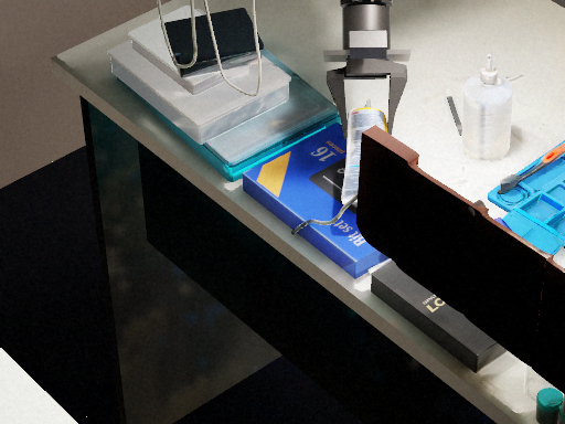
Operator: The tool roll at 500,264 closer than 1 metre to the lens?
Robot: no
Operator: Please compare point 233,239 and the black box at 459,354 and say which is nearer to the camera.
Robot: the black box at 459,354
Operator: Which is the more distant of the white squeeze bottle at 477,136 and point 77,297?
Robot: point 77,297
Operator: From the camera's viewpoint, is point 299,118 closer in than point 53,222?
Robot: yes
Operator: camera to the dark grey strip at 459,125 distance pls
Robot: 2.17 metres
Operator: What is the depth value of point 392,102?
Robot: 2.02 metres
